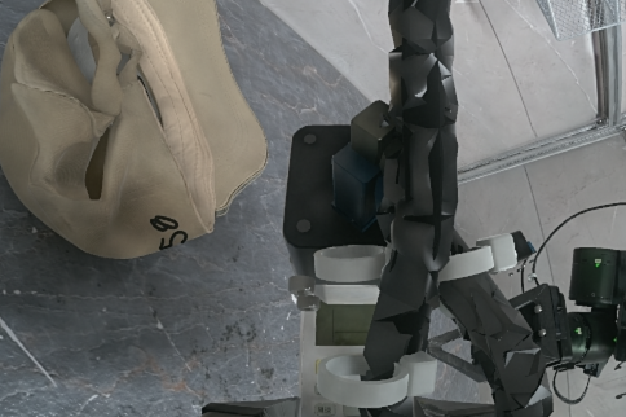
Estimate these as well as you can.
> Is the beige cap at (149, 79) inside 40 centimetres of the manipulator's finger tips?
Yes
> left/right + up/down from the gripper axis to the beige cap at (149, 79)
Left by 14.1 centimetres, up by 19.5 centimetres
